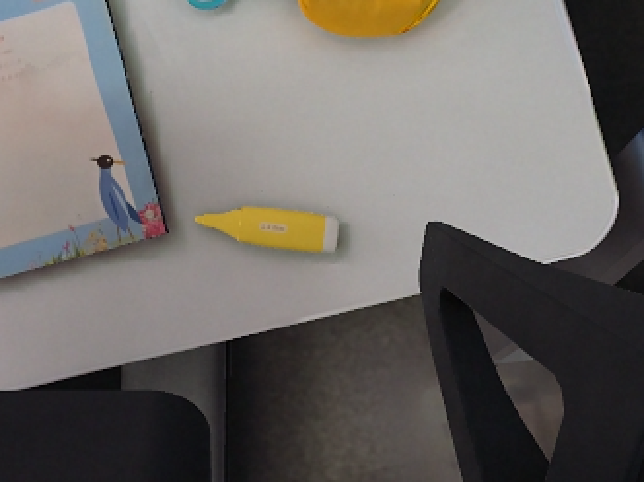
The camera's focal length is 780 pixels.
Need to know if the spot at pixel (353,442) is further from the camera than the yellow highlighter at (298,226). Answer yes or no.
yes
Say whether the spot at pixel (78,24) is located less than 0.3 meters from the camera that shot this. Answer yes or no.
no
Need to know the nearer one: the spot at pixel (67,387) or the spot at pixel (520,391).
the spot at pixel (67,387)
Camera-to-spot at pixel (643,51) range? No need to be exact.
~1.33 meters
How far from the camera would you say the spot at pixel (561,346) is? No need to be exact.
~0.10 meters
